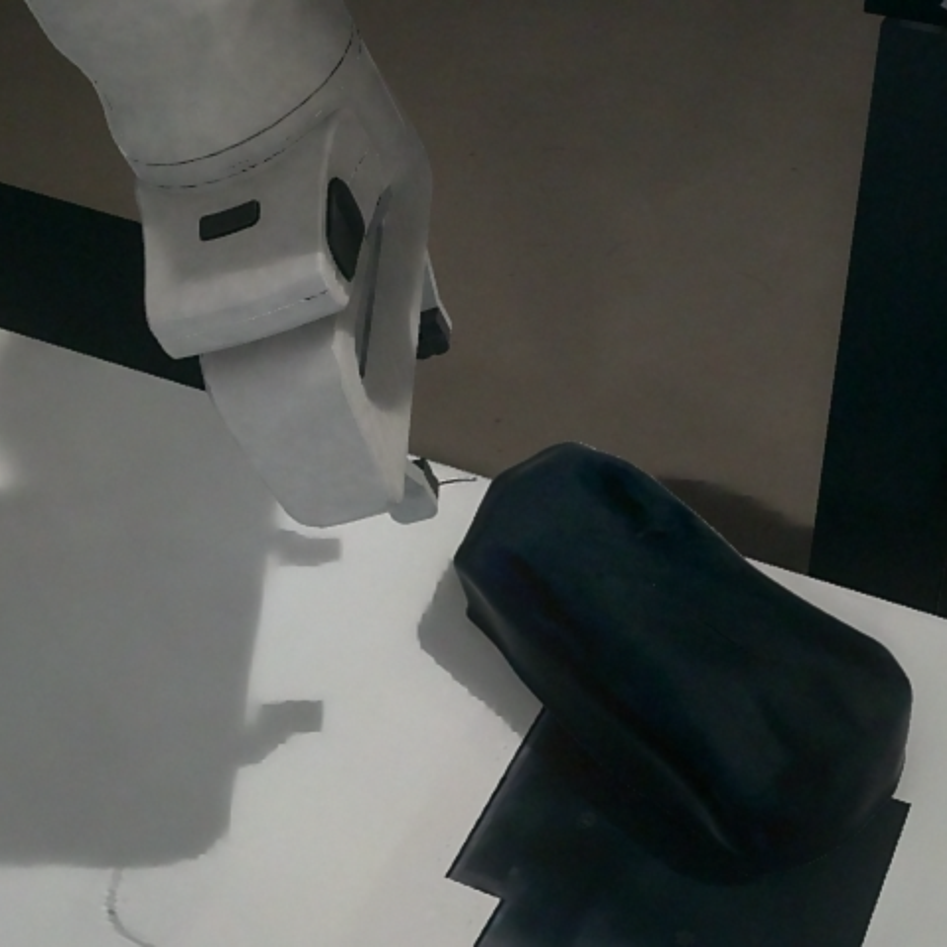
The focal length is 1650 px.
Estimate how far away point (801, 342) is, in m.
2.028
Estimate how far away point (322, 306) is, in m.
0.503
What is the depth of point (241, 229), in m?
0.514
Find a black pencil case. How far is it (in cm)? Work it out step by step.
Pixel: (650, 616)
Edges: (480, 503), (879, 810)
Apparent span = sqrt((879 - 480)^2 + (810 - 503)^2) = 503 px
Physical span ≈ 19.5 cm
Distance = focal length * physical span / apparent span = 1650 * 19.5 / 503 = 64.0 cm
